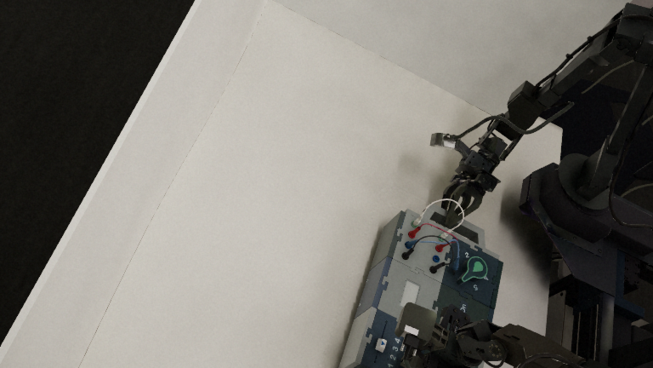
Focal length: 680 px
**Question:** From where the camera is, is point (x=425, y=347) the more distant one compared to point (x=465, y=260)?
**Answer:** No.

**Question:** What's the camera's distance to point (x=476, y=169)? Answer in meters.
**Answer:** About 1.25 meters.

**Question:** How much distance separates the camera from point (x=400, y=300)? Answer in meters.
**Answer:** About 1.16 meters.

